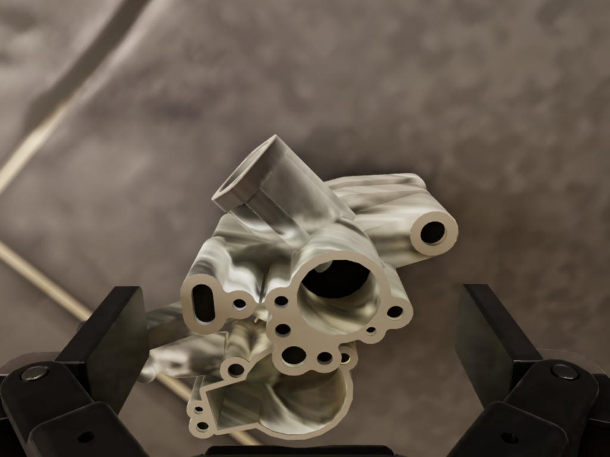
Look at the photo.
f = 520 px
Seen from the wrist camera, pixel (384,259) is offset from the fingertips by 3 centimetres to the right.
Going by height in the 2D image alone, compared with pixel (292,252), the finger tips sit lower.
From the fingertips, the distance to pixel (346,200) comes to 5 centimetres.
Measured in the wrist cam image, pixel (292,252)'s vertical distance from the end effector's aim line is 1 centimetre up.
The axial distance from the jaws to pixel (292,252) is 1 centimetre.
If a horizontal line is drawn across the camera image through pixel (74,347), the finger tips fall above it.
